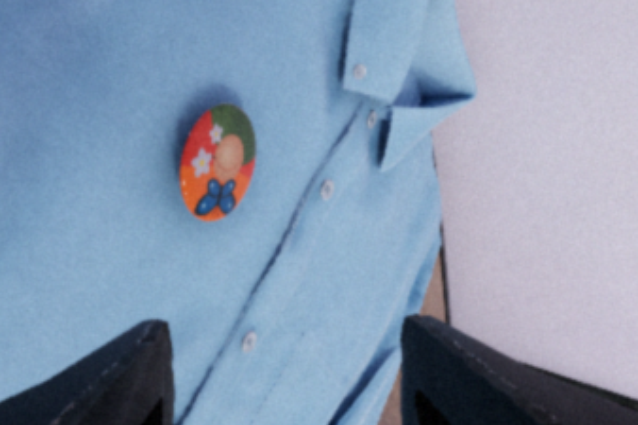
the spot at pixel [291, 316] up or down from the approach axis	Down
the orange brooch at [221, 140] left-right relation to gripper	Left
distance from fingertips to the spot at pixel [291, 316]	18.1cm
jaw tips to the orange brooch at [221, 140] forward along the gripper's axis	9.8cm
